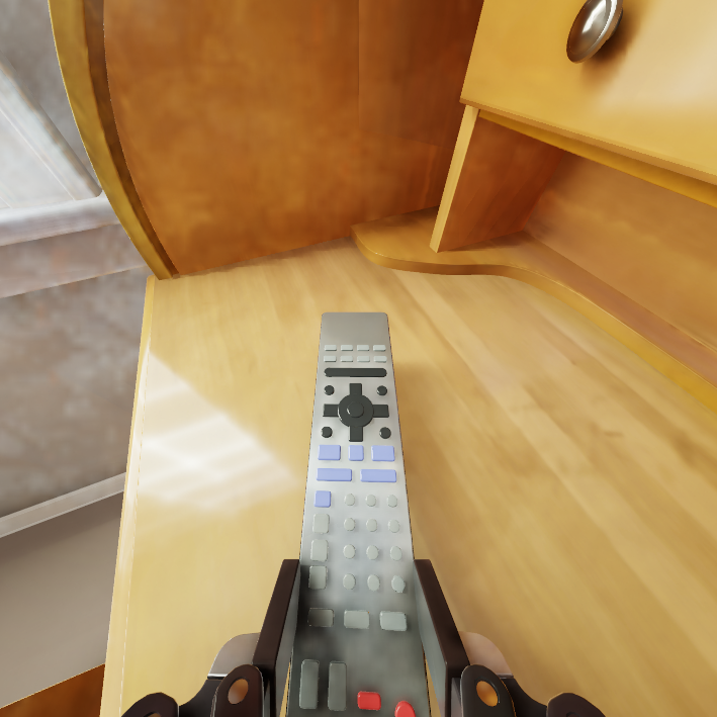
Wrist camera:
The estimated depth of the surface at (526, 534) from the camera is 16.6 cm.
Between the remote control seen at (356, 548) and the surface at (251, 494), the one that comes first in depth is the remote control seen at (356, 548).
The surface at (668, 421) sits 21.5 cm from the camera.
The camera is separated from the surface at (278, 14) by 20.7 cm.
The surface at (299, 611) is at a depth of 9.8 cm.
